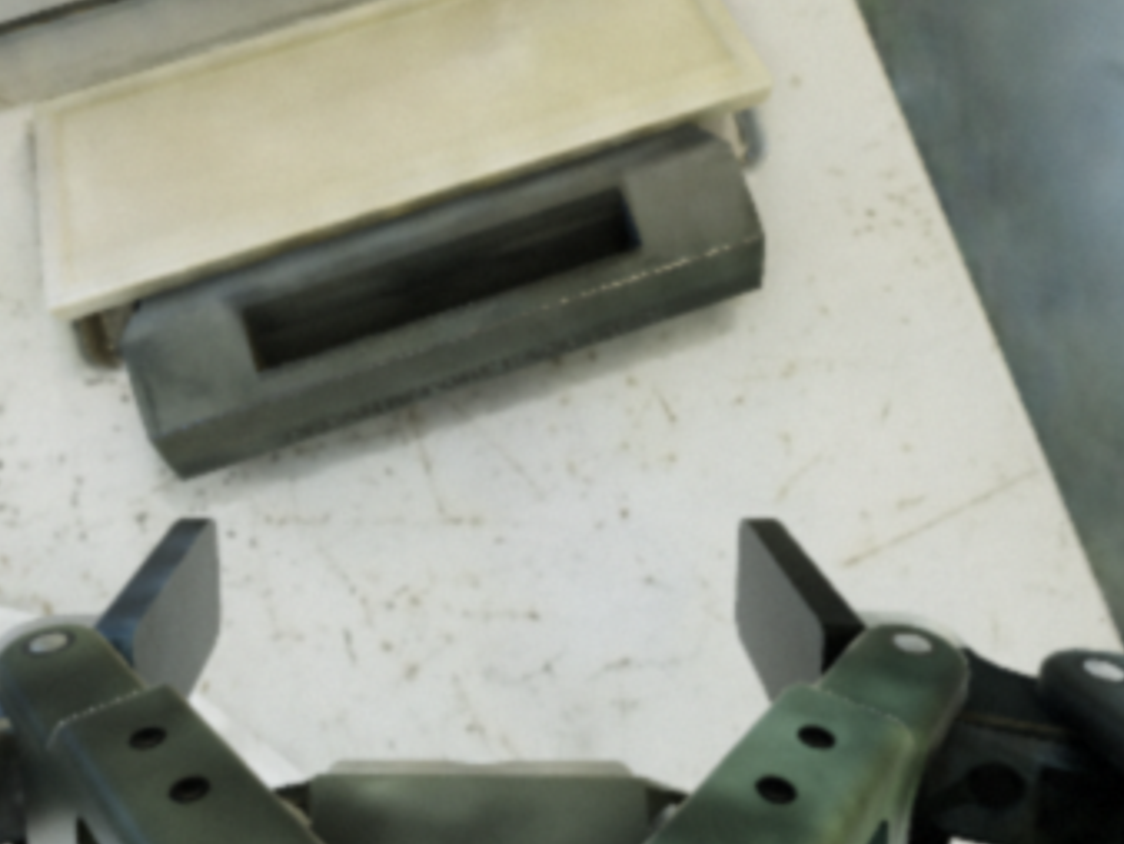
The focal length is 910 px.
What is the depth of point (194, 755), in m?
0.081
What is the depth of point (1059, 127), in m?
0.367
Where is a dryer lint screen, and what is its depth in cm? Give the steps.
Position in the image: (487, 247)
Opposite edges: (136, 398), (751, 193)
Span in the image = sqrt((751 - 136)^2 + (398 - 193)^2) = 648 px
Real span ≈ 17.8 cm
Depth = focal length * real span / span in the image = 910 * 17.8 / 648 = 25.0 cm
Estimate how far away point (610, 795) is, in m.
0.084
